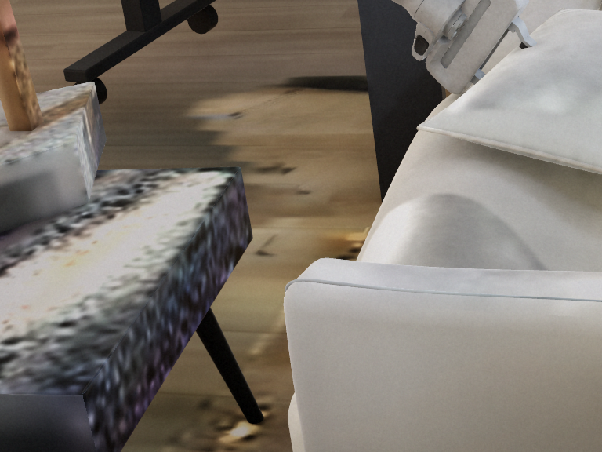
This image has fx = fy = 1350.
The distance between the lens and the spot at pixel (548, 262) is 5.3 ft.
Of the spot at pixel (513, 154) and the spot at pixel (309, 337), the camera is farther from the spot at pixel (513, 154).
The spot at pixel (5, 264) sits 5.7 ft from the camera.
